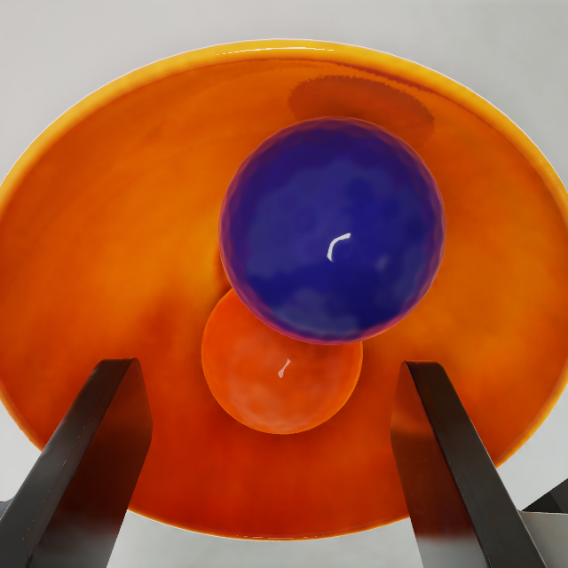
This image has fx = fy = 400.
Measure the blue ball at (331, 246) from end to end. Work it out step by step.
Real size ~ 3.8 cm
Edges: (331, 116), (331, 345)
Size in the image = 345 - 116 = 229 px
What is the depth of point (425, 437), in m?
0.061
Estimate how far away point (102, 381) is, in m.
0.066
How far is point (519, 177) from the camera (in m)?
0.066
